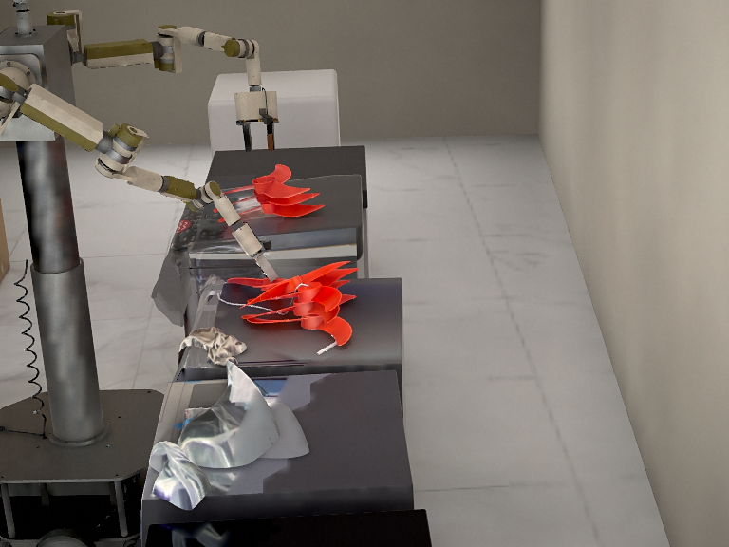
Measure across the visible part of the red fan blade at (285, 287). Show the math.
True size ≈ 32.8 cm
Edges: (241, 306), (348, 261)
Size in the image = √((348 - 241)² + (306 - 261)²) = 116 px
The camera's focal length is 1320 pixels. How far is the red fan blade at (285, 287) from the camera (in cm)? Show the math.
Distance = focal length × true size / size in the image = 1320 × 32.8 / 116 = 373.2 cm
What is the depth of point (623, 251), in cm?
494.6
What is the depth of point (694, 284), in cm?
366.3
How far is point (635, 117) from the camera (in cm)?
459.4
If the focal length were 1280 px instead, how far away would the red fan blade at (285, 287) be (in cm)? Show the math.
Distance = focal length × true size / size in the image = 1280 × 32.8 / 116 = 361.9 cm
